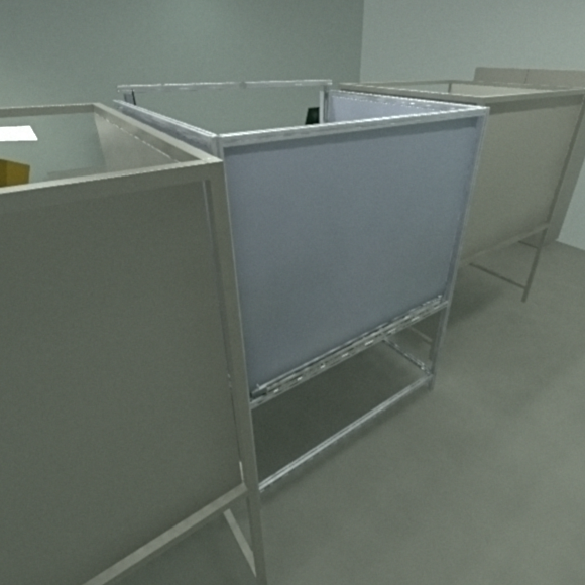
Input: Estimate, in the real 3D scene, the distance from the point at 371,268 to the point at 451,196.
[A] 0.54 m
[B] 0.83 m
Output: A
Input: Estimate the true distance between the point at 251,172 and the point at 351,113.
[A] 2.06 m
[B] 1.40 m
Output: B
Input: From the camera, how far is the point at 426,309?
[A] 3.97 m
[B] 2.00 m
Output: B
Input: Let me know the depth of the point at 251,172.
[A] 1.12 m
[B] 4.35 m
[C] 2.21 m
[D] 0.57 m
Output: A
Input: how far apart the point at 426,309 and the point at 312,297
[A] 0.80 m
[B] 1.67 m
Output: A
